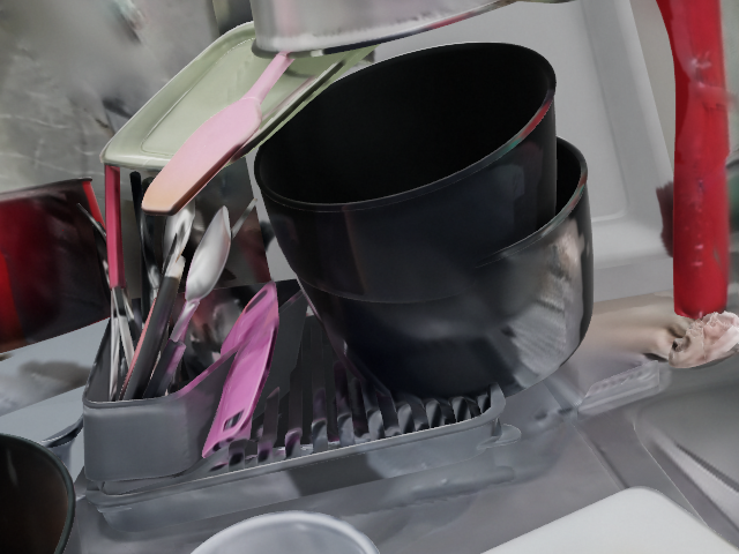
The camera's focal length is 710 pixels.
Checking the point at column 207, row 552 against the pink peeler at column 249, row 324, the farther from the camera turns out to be the pink peeler at column 249, row 324.
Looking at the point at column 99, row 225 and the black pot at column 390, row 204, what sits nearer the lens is the black pot at column 390, row 204.
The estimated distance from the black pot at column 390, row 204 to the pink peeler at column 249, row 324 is 5.5 inches.
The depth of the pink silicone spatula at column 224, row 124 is 14.1 inches.
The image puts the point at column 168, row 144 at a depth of 17.9 inches.
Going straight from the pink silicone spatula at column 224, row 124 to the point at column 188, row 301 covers 4.1 inches.
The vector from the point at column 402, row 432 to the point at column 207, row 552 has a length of 7.5 inches.
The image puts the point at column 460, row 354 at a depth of 16.8 inches.
